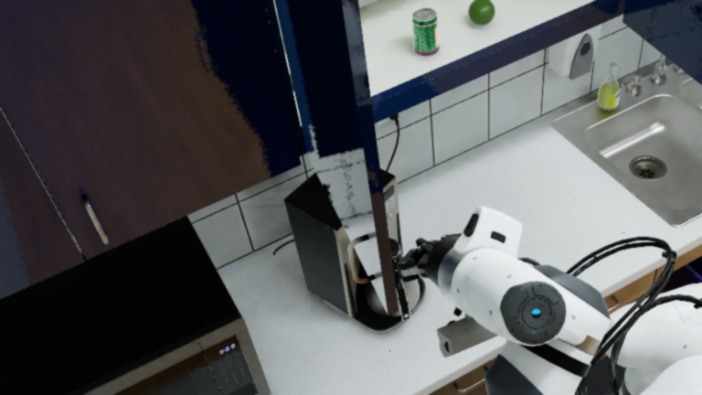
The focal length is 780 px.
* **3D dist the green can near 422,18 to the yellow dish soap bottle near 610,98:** 1.02 m
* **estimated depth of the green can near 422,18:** 1.65 m
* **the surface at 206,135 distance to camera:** 1.46 m
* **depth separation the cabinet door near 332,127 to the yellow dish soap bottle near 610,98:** 1.20 m
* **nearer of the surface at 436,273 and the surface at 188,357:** the surface at 436,273
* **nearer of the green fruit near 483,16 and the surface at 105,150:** the surface at 105,150
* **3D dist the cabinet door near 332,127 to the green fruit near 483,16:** 0.65 m
